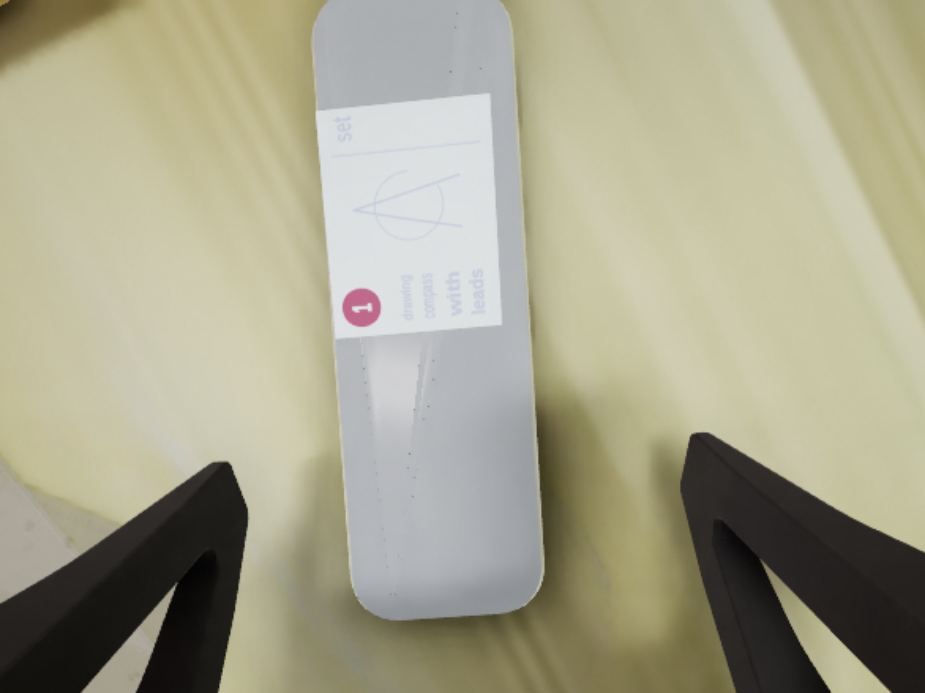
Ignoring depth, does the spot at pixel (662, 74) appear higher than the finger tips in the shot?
yes
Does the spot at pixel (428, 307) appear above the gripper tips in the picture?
yes
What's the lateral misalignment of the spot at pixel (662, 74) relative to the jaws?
2.0 inches to the right
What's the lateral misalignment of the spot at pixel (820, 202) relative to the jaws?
3.5 inches to the right
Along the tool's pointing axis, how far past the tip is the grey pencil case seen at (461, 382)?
1.1 inches
